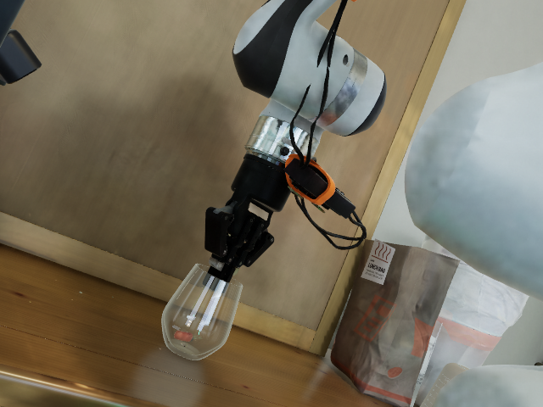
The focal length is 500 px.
The camera sees the clear stemless glass at (213, 298) at a depth of 24 in.
The distance from the camera to the brown paper bag at (374, 319) is 36 in.
As the crow flies, the clear stemless glass at (213, 298) to pixel (181, 104) is 15 in.
Pixel (228, 51) lies at roughly 35 in from the camera.
The picture puts pixel (61, 64) at a depth of 30 in.
Pixel (529, 164) sits 9 in from the camera.
